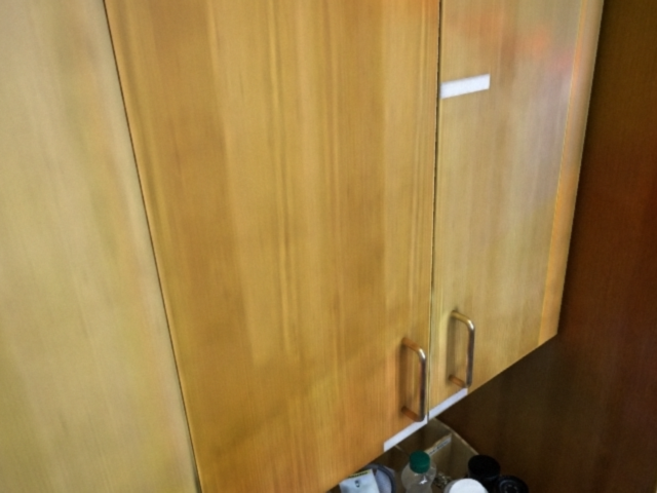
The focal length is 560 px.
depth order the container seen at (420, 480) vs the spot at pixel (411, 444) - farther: the spot at pixel (411, 444)
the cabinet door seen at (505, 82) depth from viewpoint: 24.0 inches
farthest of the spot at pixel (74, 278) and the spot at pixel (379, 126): the spot at pixel (379, 126)
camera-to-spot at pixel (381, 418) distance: 25.5 inches
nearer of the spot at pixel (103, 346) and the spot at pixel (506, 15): the spot at pixel (103, 346)
